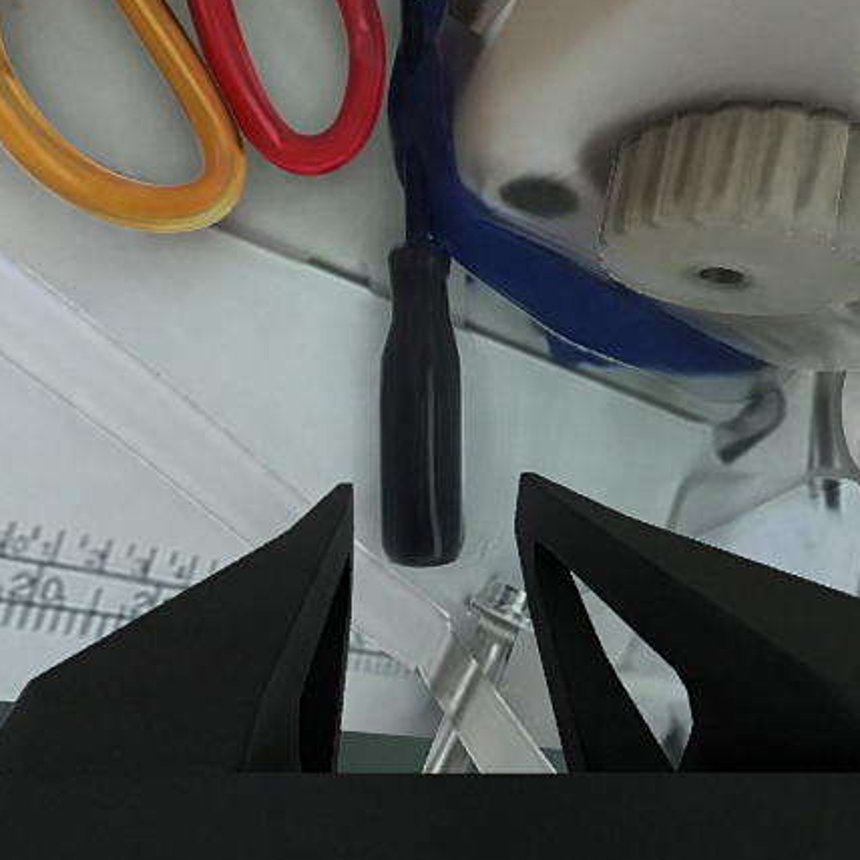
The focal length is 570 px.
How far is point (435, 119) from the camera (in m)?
0.15
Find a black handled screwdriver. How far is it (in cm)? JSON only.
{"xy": [416, 437], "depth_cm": 14.5}
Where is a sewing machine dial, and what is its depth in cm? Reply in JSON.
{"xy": [708, 207], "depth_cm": 8.4}
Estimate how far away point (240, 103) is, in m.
0.14
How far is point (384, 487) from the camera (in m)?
0.15
